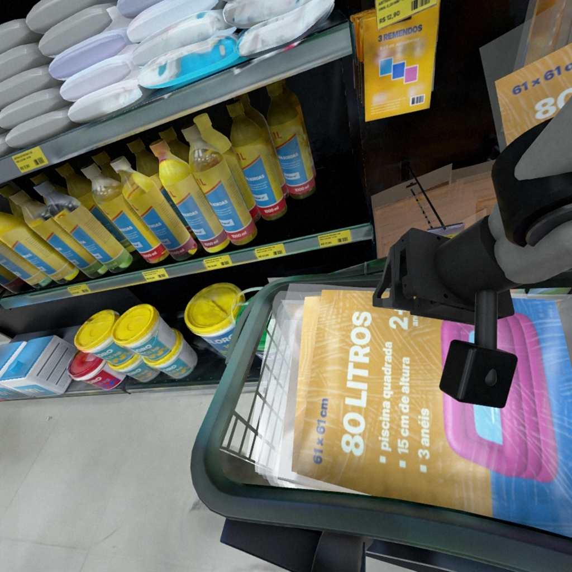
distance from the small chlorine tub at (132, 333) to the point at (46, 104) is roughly 798 mm
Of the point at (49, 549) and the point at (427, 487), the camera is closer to the point at (427, 487).
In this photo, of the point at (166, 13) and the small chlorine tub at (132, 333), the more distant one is the small chlorine tub at (132, 333).
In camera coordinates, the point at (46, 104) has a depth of 503 mm.
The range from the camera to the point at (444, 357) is 326 mm.
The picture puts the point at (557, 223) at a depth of 135 mm.
